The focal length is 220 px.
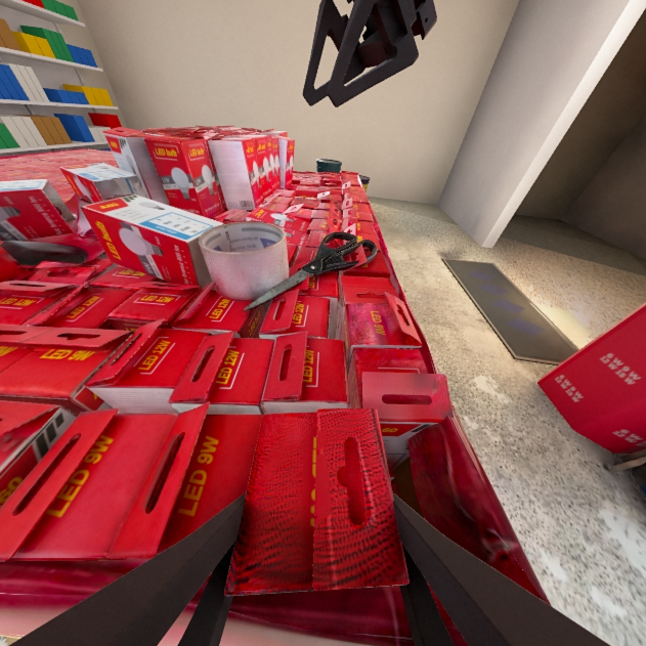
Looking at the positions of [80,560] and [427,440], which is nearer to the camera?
[80,560]

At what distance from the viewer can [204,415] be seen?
0.372 ft

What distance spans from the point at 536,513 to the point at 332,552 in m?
1.385

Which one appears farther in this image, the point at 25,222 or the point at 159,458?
the point at 25,222

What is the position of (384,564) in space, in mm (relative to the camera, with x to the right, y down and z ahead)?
(20, 79, 71)

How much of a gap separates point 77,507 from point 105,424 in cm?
3.5

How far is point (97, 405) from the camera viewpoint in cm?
15.3

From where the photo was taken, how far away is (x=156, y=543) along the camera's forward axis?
0.267ft

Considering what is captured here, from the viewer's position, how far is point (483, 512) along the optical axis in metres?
0.099

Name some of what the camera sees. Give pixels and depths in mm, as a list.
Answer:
- box [299, 473]: 92 mm
- grey door mat [516, 351]: 1529 mm

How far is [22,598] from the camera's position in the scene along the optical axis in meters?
0.078

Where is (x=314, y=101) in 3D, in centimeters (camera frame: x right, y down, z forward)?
(-0.9, -26.7, 26.2)

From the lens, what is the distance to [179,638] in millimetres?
94

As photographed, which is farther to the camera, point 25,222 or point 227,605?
point 25,222

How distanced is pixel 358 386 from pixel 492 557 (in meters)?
0.094

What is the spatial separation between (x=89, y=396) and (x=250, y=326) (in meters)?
0.115

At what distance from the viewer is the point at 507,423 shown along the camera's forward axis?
1153 millimetres

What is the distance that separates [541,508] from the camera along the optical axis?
0.896 m
